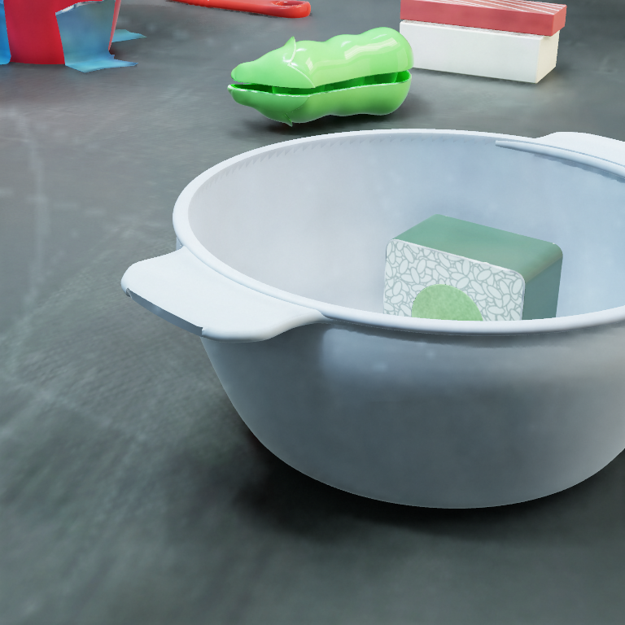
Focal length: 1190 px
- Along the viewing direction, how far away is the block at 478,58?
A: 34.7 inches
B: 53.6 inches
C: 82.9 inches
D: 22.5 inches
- D
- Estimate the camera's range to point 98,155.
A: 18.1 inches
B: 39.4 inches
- A
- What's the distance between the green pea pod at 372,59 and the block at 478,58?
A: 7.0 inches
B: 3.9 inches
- B
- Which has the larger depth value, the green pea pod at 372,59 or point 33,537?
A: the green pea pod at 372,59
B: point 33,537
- A
